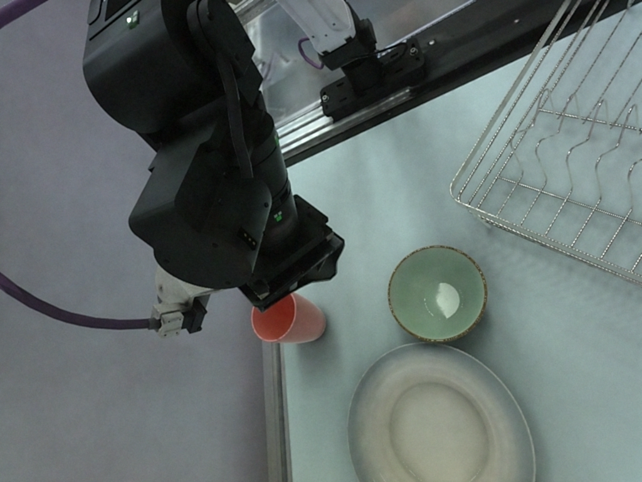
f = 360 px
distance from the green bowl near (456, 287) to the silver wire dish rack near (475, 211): 4.8 inches.
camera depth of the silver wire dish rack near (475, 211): 16.1 inches.
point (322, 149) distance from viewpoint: 28.8 inches.
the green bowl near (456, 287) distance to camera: 19.1 inches.
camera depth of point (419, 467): 17.5 inches.
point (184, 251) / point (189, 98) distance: 3.3 inches.
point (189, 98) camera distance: 7.9 inches.
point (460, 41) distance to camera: 24.6 inches.
